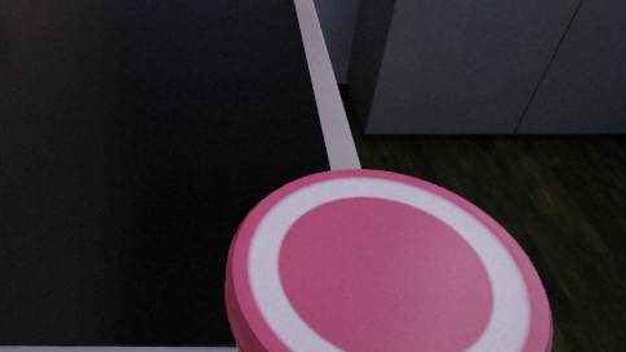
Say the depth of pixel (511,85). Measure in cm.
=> 193.1 cm
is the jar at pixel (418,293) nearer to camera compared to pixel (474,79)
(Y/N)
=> Y
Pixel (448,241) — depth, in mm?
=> 137 mm
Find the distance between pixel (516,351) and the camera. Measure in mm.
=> 113 mm
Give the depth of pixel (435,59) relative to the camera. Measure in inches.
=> 71.2 in
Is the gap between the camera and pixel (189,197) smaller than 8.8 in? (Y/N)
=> N
